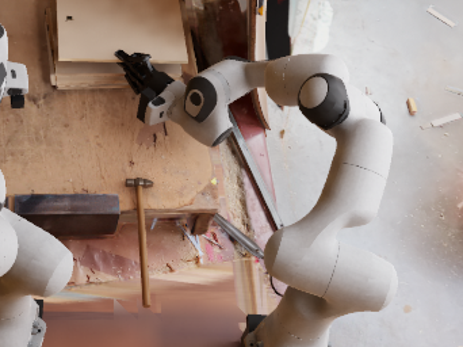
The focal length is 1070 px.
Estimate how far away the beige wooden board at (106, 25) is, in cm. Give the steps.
Real size ≈ 31.7 cm
Edge pixels: (57, 25), (182, 27)
Apparent size = √((182 − 57)² + (27 − 25)²) = 125 px
Distance from the camera = focal length × real size / apparent size = 1070 × 31.7 / 125 = 271.4 cm
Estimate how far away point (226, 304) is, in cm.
247.0
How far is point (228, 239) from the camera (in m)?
2.581
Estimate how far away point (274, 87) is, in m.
2.264
